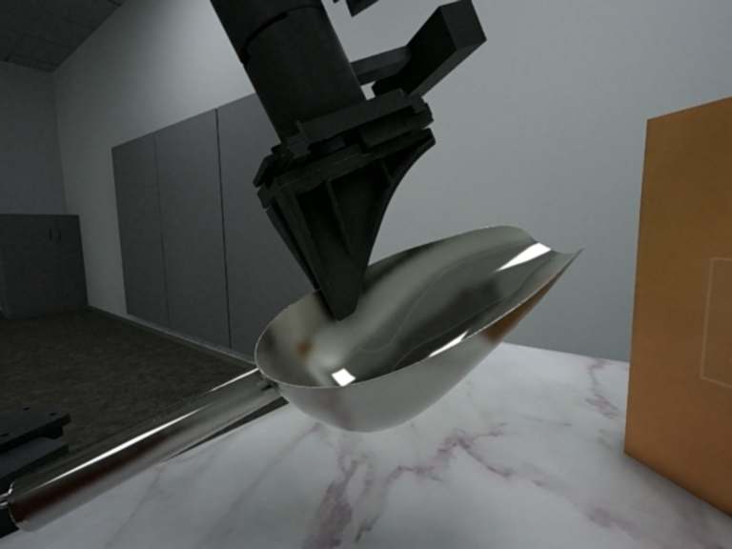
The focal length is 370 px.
Measure how far the shiny metal scoop seen at 335,382 and point 614,122 are from each other.

50.9 inches.

Which lies at the greater depth: point 324,22 or point 216,542?

Point 216,542.

What's the distance to the shiny metal scoop seen at 335,382 from the camera position?

8.1 inches.

camera to point 614,122 distance pls

43.9 inches.

How far back from the lens is point 464,371?

5.9 inches.

